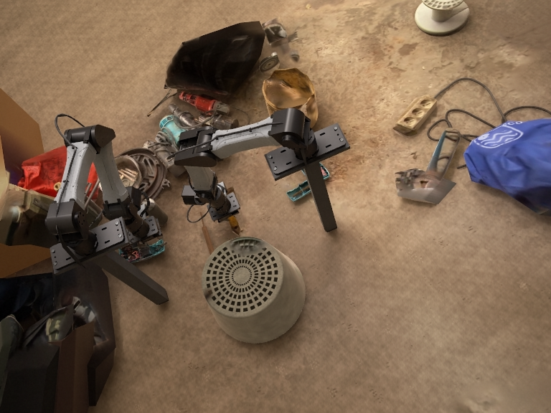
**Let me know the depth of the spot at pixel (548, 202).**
Approx. 1.70 m.

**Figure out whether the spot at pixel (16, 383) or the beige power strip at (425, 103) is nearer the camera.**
The spot at pixel (16, 383).

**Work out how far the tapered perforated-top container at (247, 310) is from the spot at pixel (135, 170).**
Approx. 0.79 m.

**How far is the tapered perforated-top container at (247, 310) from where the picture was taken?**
Approx. 1.62 m.

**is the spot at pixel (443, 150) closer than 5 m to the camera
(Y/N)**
Y.

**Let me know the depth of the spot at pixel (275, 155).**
Approx. 1.45 m.

